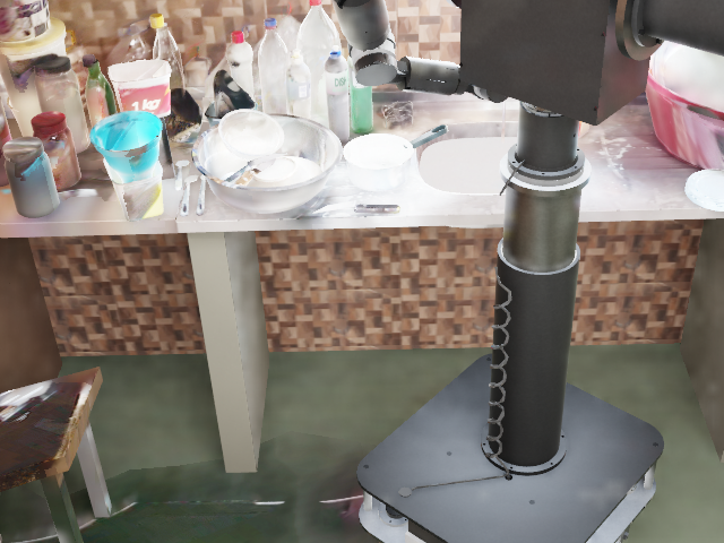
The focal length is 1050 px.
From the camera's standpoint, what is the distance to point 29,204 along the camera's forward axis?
2.447m

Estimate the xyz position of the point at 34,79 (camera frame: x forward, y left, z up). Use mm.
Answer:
(2610, 814, 477)

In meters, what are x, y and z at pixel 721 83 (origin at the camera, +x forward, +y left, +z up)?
(2.374, -0.812, 0.426)

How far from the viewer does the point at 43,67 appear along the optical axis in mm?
2577

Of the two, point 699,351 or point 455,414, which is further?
point 699,351

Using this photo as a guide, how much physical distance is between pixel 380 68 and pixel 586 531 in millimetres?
1109

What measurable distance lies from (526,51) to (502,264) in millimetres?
483

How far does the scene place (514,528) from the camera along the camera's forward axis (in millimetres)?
2298

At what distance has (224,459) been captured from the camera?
2984 millimetres

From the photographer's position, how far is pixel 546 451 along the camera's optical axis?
95.04 inches

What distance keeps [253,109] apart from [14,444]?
3.338 ft

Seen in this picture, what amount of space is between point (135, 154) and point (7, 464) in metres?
0.778

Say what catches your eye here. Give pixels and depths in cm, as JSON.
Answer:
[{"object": "grey cylindrical container", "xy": [37, 190], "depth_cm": 243.3}, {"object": "sink basin", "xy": [494, 131], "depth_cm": 278.4}]

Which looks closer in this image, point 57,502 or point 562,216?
point 562,216

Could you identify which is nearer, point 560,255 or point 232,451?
point 560,255

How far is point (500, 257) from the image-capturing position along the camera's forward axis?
2150 millimetres

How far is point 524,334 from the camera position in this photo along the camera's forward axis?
2.197 m

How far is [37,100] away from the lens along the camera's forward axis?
2.647 metres
